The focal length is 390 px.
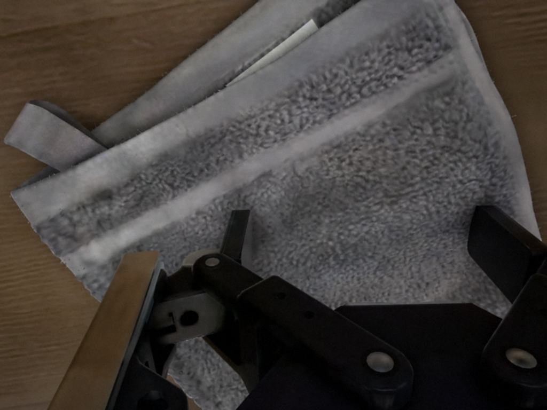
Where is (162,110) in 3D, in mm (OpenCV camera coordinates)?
(-44, -38, 156)

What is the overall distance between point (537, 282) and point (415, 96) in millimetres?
74

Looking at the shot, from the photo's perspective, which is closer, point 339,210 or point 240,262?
point 240,262

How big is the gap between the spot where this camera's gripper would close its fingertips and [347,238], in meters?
0.020

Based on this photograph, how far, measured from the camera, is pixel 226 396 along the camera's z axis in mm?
180

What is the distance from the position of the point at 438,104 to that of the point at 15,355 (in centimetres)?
24.1

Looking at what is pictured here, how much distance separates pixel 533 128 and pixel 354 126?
79 mm

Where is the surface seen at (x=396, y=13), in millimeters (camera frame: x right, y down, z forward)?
(41, -63, 129)

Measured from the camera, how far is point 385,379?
0.221ft

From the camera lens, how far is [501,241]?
133 millimetres

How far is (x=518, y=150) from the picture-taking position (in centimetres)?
14.1

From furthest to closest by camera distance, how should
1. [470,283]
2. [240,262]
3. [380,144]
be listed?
[470,283] > [380,144] > [240,262]

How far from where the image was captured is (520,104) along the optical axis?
6.21 inches

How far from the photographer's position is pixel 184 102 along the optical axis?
0.506ft

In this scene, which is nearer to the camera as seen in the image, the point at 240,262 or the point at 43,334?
the point at 240,262

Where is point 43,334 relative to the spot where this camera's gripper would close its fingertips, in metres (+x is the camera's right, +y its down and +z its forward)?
(-0.155, 0.065, 0.034)

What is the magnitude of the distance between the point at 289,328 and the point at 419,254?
103 mm

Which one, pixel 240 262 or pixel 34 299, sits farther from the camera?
pixel 34 299

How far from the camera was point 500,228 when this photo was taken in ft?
0.437

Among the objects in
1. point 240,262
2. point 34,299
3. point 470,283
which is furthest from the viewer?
point 34,299

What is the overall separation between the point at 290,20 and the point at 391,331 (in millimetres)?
111

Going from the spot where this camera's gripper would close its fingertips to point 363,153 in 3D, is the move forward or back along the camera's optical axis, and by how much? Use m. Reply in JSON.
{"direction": "back", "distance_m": 0.022}

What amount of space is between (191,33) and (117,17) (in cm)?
2.8

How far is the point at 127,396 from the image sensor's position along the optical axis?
0.071m

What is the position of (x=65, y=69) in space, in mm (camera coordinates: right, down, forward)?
(-82, -53, 153)

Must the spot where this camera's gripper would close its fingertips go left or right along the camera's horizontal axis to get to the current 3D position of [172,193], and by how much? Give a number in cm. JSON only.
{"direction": "left", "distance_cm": 7.5}

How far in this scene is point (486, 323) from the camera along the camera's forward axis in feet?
0.291
